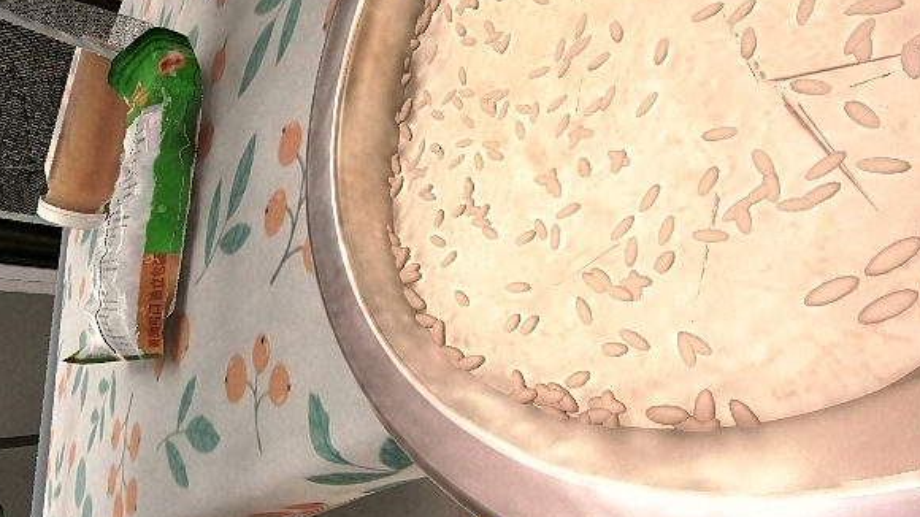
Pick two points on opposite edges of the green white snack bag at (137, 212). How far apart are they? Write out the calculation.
Real size ≈ 19.7 cm
Edges: (114, 361), (167, 28)
Size in pixels = √((167 - 114)² + (361 - 28)²) = 337 px
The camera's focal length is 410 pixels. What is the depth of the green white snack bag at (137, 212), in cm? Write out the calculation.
Depth = focal length · real size / size in pixels = 410 · 19.7 / 337 = 24.0 cm
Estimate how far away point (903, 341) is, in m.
0.044
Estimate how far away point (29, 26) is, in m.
0.278
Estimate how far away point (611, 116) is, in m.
0.066
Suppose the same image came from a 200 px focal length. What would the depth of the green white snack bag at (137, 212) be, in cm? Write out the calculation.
Depth = focal length · real size / size in pixels = 200 · 19.7 / 337 = 11.7 cm
